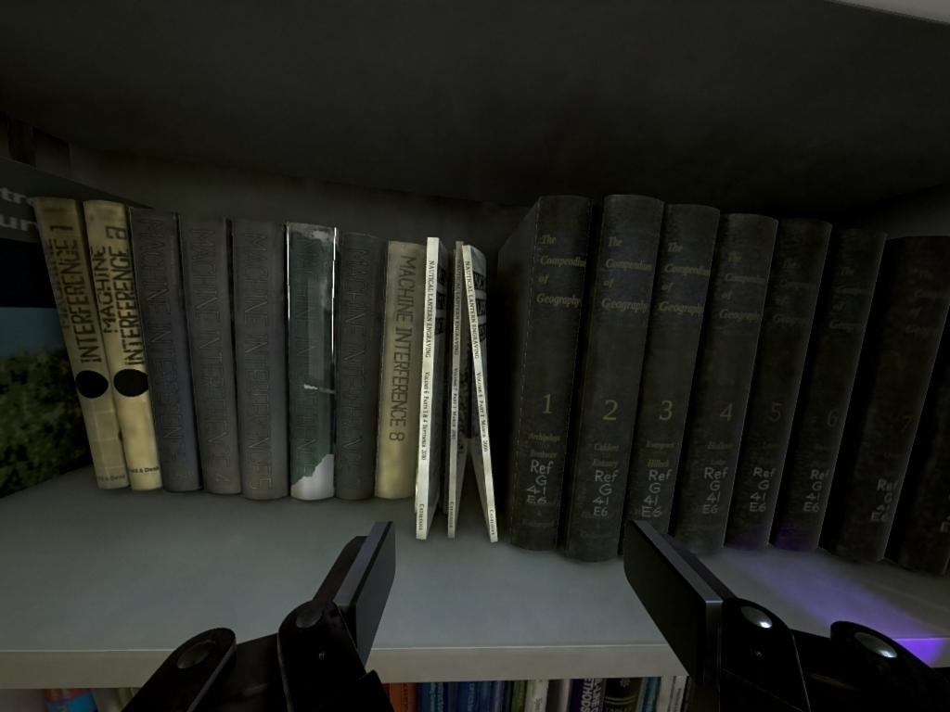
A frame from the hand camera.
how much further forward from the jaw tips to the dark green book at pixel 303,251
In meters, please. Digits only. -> 0.142
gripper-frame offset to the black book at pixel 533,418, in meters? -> right 0.034 / up 0.015 / forward 0.116
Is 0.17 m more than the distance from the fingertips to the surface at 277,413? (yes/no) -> No.
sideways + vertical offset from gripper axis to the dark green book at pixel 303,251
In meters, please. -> left 0.161 / up 0.153
